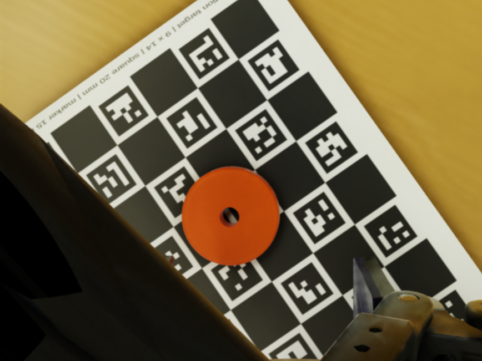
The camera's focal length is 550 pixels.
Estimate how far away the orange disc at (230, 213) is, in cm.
21.1
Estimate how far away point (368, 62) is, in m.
0.23
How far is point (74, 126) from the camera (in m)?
0.22
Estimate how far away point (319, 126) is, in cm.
21.9
